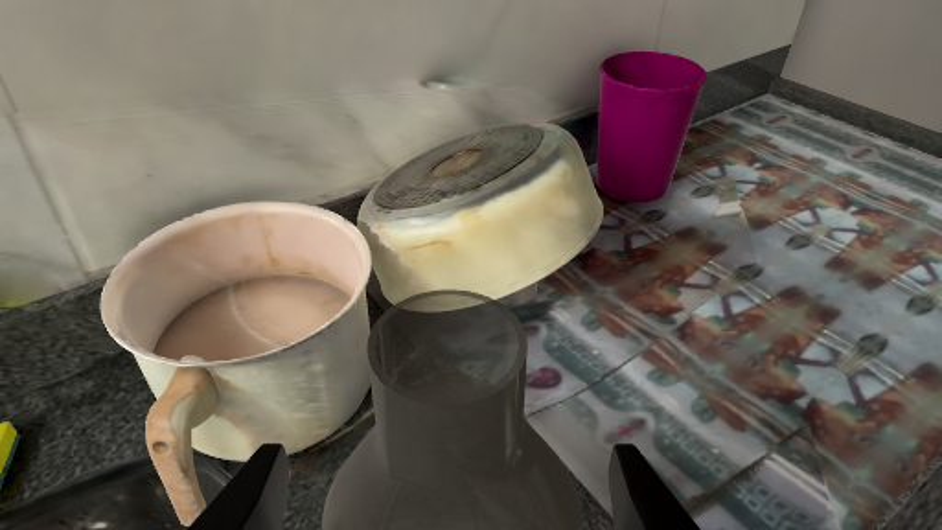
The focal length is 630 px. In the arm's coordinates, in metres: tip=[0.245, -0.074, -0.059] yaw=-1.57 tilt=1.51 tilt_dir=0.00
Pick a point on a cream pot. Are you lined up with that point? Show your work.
Cream pot: at (243, 343)
Where the gripper would land if it went straight down: below the picture
Offset right in the picture: about -0.158 m
Offset up in the picture: about 0.244 m
Picture right, in the arm's axes = (cos(yaw), sin(yaw)) = (cos(-1.57), sin(-1.57)) = (0.001, -1.000)
Picture up, in the arm's axes = (-sin(yaw), cos(yaw)) = (1.000, 0.001)
Move = offset right * picture right + offset up * picture up = -0.158 * (0.001, -1.000) + 0.244 * (1.000, 0.001) = (0.244, 0.158) m
Target = tip + move = (0.245, -0.074) + (0.244, 0.158) = (0.489, 0.084) m
Distance to move = sqrt(0.244^2 + 0.158^2) = 0.291 m
Lined up (within 0.02 m)? 0.291 >= 0.02, so no
